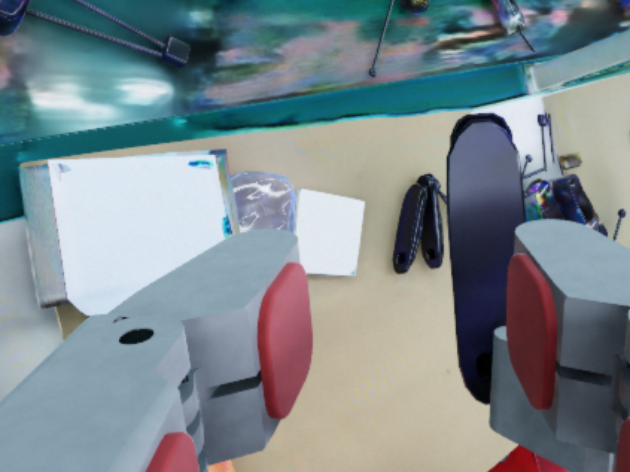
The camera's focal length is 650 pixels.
**In this picture, how far from the camera is point <9, 437>? Say it as you would aloud.**
nine centimetres

**how far away is point <85, 42> from the camera in this shot
Say it as you would aloud.**
fifty-four centimetres

**point <383, 210> further from lens than point <242, 395>
Answer yes or no.**
yes

**Camera distance of point <487, 67>? Say it as you would aloud.**
eighty-seven centimetres

